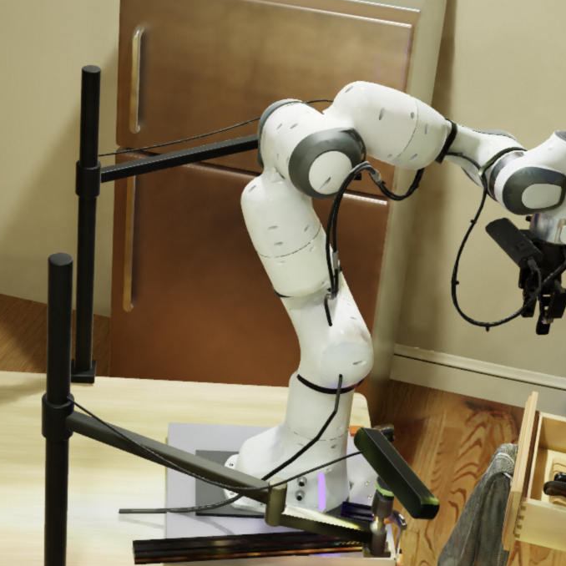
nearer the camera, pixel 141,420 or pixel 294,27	pixel 141,420
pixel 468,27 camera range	3.86 metres
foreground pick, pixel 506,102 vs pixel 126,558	pixel 126,558
